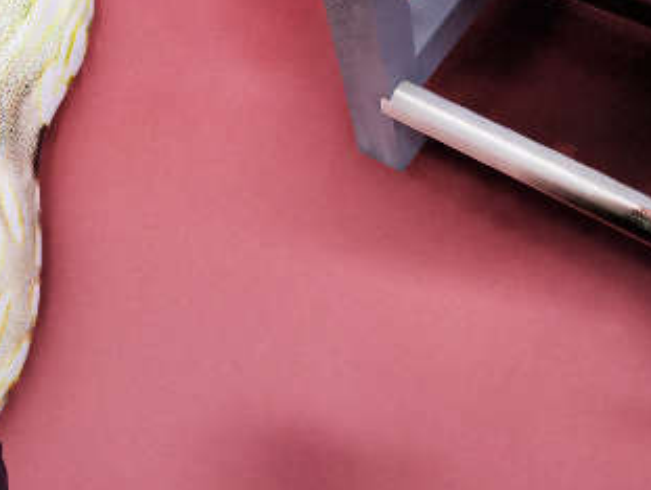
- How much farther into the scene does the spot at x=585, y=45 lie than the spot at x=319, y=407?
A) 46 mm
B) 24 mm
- A) 46 mm
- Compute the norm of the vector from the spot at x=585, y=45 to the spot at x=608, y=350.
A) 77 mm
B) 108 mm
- B) 108 mm
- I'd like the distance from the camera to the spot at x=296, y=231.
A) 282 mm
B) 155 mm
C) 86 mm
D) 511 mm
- A) 282 mm
